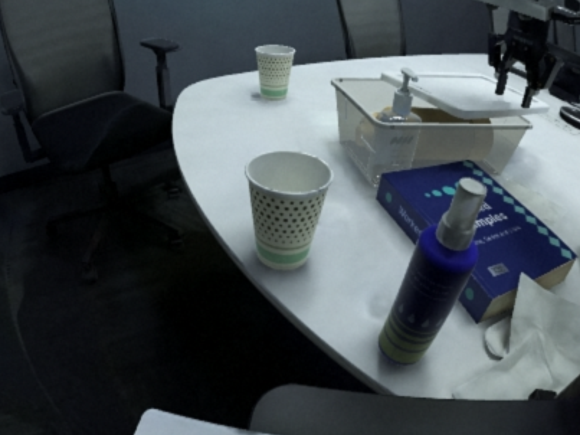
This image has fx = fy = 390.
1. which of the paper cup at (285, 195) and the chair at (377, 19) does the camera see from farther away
The chair.
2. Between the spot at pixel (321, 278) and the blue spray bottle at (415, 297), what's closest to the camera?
The blue spray bottle at (415, 297).
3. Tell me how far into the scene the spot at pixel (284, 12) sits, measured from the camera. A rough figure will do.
198 centimetres.
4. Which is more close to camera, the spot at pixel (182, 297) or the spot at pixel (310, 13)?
The spot at pixel (182, 297).
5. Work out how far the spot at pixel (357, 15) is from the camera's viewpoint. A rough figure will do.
157 centimetres.
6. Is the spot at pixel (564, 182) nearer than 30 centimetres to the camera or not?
No.
